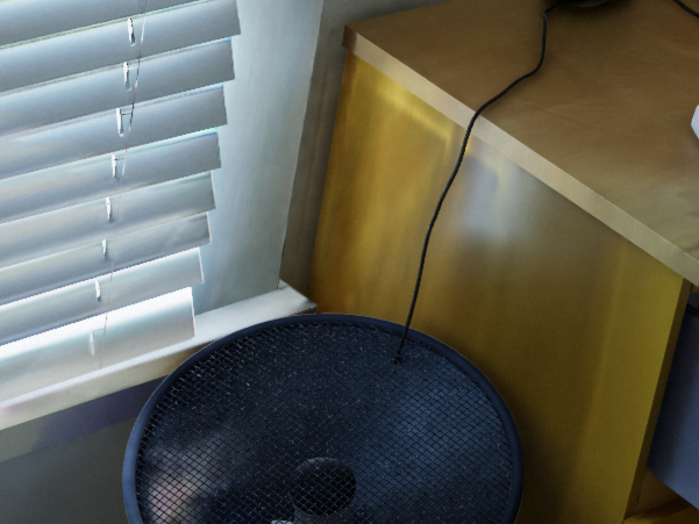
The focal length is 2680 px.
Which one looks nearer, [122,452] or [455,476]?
[455,476]

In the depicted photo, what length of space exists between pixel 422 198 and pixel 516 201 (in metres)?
0.13

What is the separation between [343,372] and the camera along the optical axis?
2505mm

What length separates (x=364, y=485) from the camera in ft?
7.74

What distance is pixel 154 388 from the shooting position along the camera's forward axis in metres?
2.56

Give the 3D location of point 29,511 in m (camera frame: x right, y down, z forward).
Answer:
(-0.309, 0.242, 2.596)

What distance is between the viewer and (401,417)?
2.41 meters

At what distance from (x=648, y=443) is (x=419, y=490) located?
0.21 metres

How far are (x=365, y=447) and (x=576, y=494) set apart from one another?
8.05 inches

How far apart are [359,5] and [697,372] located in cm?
51.2

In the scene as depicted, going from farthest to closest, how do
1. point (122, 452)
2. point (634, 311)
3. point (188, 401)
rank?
point (122, 452)
point (188, 401)
point (634, 311)

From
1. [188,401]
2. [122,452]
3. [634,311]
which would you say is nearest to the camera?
[634,311]

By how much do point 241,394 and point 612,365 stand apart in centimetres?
34.2

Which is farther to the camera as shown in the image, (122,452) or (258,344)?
(122,452)

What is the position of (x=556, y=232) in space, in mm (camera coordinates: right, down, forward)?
(183, -26, 2363)

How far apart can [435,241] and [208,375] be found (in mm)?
245

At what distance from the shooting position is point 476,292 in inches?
97.09

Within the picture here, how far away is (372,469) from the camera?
236.9 cm

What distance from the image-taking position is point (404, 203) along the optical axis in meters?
2.52

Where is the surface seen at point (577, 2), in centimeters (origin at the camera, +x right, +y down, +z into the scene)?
(22.3, -25.3, 261.1)

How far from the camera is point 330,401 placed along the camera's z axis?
95.43 inches

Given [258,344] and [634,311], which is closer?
[634,311]

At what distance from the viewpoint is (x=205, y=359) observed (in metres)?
2.48
